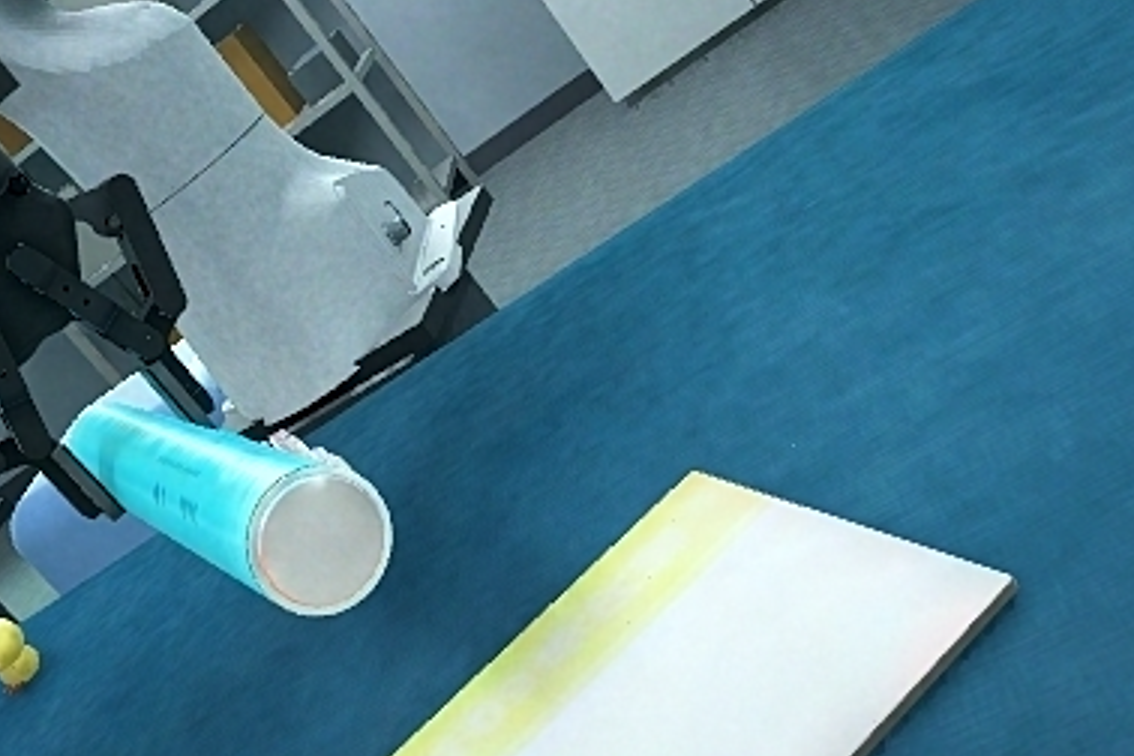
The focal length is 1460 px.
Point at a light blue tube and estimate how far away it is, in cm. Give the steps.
Position in the image: (214, 496)
Edge pixels: (195, 552), (264, 441)
Size in the image = sqrt((264 - 195)**2 + (552 - 441)**2) = 131 px
Actual size ~ 4.1 cm
Depth = focal length * actual size / size in the image = 1460 * 4.1 / 131 = 45.7 cm
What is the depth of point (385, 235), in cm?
86.6
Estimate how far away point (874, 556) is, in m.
0.38
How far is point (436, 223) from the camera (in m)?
0.95
